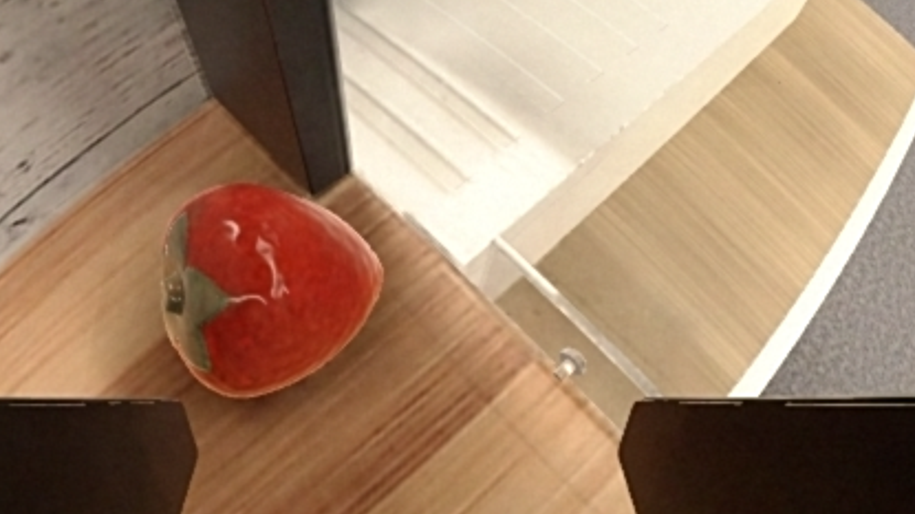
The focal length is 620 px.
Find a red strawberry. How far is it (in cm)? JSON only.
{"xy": [250, 336], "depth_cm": 10.0}
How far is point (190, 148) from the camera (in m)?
0.155
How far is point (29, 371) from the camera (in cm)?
13.3
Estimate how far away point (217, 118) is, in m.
0.159
